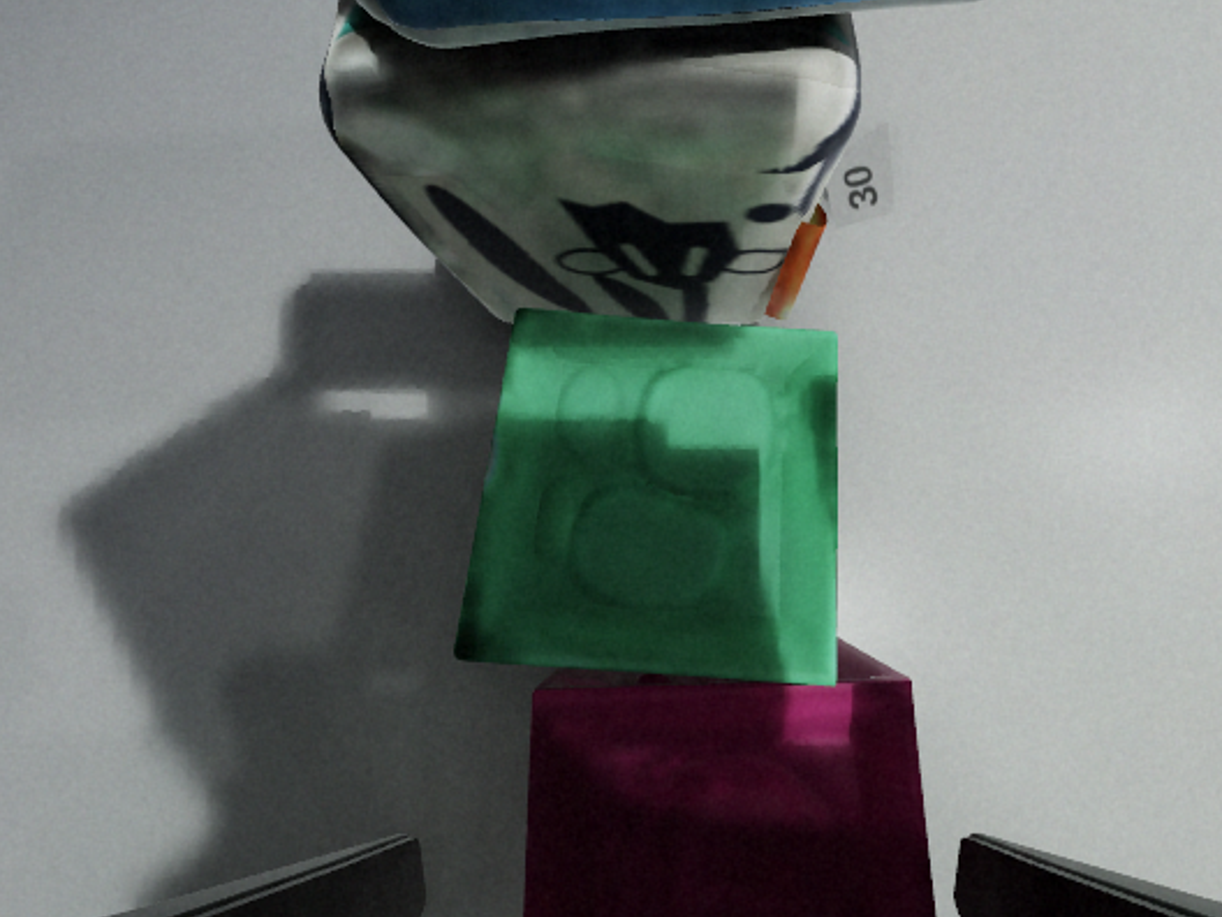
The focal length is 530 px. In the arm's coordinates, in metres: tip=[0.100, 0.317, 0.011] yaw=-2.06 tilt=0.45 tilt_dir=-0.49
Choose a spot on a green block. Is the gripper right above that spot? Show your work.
Green block: pixel (609, 512)
Where the gripper would land: (690, 750)
Error right in the picture ≈ -0.012 m
Error up in the picture ≈ 0.048 m
Picture right, in the arm's axes = (cos(yaw), sin(yaw)) = (cos(-2.06), sin(-2.06)) = (-0.470, -0.883)
Picture up, in the arm's axes = (-sin(yaw), cos(yaw)) = (0.883, -0.470)
Move = error right × picture right + error up × picture up = -0.012 × (-0.470, -0.883) + 0.048 × (0.883, -0.470) = (0.048, -0.012) m
New position = tip + move = (0.100, 0.317) + (0.048, -0.012) = (0.148, 0.305) m
Distance to move = √(0.048² + (-0.012)²) = 0.049 m
Lined up (within 0.02 m)? 0.049 ≥ 0.02, so no
